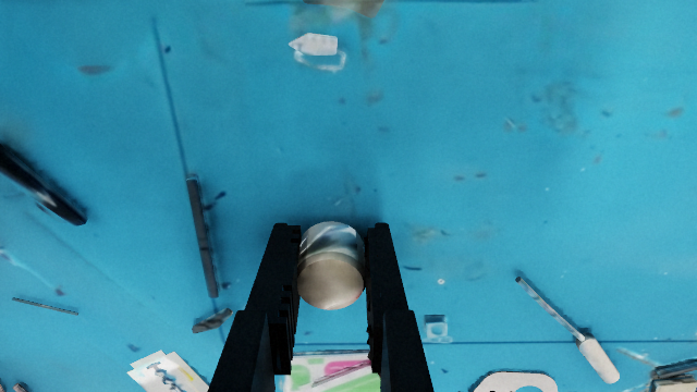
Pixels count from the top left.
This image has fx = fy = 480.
Say the depth of the short cylinder at [337, 246]. I need it in cm. Return JSON.
=> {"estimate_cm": 12.2}
Tell me how far into the scene the flat white rectangle at [148, 384] sits, measured from the camera. I need it in cm. Return JSON.
=> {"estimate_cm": 17.7}
Which is nearer in depth, the spot at [22, 382] or the spot at [553, 162]? Return JSON.
=> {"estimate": "spot at [553, 162]"}
